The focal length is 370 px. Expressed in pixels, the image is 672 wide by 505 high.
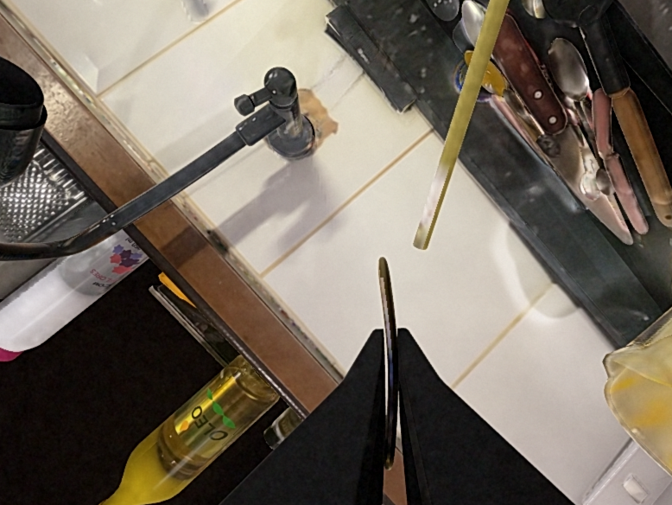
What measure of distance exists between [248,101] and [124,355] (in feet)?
1.861

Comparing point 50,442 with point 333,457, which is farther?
point 50,442

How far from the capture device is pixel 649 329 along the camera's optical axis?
0.562 feet

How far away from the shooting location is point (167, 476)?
41.6 cm

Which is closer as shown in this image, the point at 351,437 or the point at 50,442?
the point at 351,437

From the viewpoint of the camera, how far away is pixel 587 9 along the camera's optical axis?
265 millimetres

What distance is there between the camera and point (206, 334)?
0.516 meters

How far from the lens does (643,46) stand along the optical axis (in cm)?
25.6

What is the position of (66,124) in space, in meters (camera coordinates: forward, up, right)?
(0.403, 0.126, -0.265)

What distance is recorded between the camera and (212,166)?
14.37 inches

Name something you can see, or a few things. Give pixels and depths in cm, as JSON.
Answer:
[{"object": "knife", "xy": [515, 54], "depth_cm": 33.6}, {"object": "yellow oil bottle", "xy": [154, 458], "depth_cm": 41.9}, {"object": "black rectangular block", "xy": [339, 15], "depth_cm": 42.7}]

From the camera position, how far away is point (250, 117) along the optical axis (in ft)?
1.191

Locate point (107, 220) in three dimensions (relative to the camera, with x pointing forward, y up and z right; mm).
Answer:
(345, 28, -195)

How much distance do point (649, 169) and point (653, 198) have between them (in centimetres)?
3.5

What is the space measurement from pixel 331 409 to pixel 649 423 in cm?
25.5

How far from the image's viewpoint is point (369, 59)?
42.6 centimetres

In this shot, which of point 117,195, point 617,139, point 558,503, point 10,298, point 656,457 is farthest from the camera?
point 10,298

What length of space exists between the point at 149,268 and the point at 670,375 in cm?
73.4
